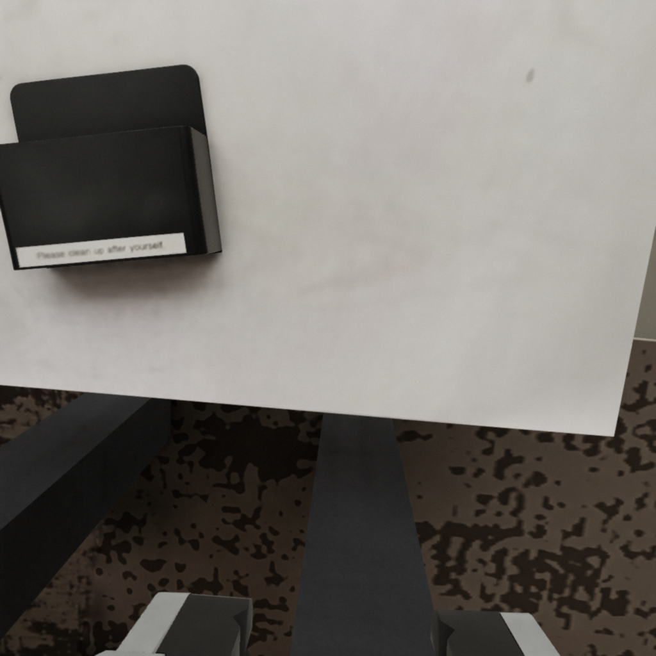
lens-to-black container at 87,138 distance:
287mm.
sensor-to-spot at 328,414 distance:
1017mm.
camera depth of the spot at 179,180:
290mm.
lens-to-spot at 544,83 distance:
308mm.
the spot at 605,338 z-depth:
338mm.
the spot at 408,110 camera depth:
314mm.
